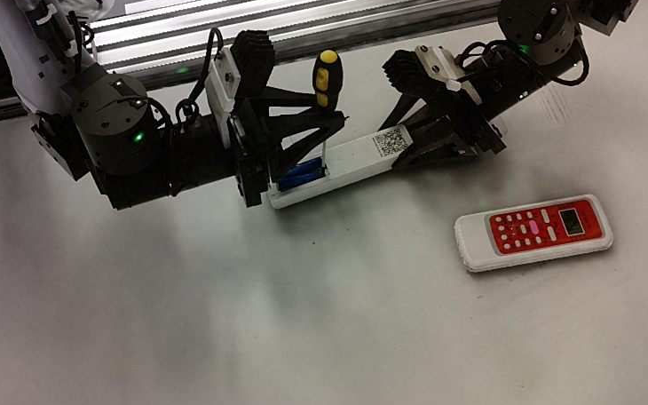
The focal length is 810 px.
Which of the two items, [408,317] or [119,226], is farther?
[119,226]

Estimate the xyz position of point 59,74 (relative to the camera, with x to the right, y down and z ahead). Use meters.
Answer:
(-0.206, -0.100, 0.629)

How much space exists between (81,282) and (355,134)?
1.002 ft

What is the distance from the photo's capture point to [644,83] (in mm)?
841

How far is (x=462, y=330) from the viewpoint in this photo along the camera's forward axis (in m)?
0.70

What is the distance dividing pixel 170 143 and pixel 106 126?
47 mm

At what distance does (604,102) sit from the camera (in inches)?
32.71

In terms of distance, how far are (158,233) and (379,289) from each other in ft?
0.72

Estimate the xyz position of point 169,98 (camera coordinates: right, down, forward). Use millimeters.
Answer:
(-166, -112, 871)

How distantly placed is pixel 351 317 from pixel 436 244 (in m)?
0.11

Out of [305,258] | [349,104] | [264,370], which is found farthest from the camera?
[349,104]

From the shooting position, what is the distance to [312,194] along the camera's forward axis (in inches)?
30.85

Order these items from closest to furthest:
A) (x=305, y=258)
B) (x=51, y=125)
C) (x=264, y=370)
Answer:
(x=51, y=125), (x=264, y=370), (x=305, y=258)

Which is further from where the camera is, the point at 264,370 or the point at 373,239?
the point at 373,239

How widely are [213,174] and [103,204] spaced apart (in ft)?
0.59

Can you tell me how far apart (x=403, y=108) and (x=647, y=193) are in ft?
0.80

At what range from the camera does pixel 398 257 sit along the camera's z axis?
74.8cm

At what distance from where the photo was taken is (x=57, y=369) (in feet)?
2.33

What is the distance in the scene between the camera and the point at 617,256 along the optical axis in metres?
0.73

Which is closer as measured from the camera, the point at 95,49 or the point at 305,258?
the point at 305,258

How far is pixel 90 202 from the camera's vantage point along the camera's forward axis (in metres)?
0.80

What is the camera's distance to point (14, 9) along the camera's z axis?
0.57 meters

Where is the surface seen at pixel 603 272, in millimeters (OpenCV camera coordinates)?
(251, 63, 727)
